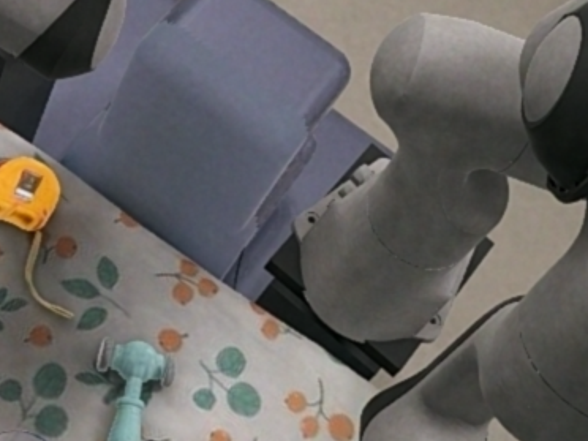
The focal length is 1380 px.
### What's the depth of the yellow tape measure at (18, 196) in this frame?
1.32 metres

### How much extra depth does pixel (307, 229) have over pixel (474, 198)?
0.20 metres

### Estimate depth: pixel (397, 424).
1.08 metres

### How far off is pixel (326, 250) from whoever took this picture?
1.38 metres

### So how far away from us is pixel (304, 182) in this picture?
1.97 metres

